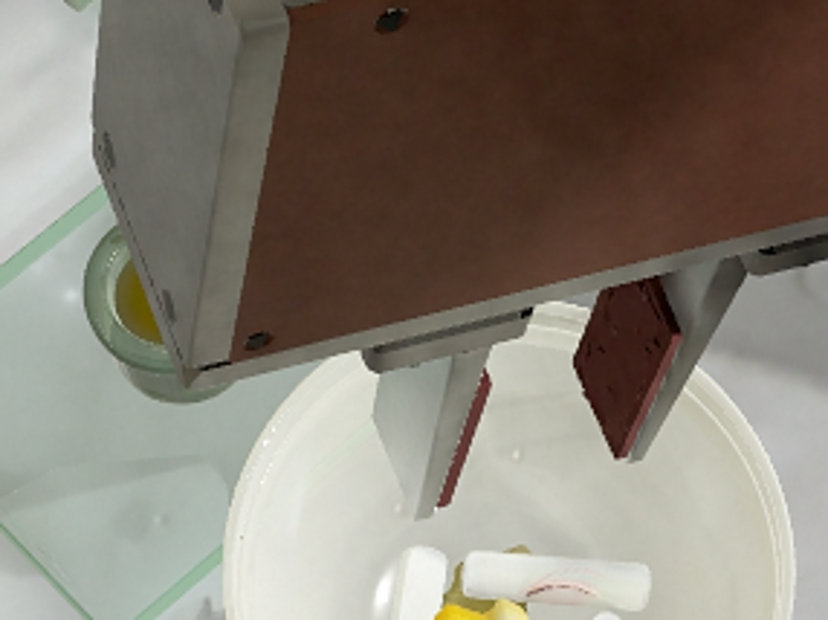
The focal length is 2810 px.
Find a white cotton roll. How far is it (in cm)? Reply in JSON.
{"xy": [583, 577], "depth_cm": 57.5}
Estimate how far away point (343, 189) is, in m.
0.359
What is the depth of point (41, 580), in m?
0.600
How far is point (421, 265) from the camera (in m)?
0.384
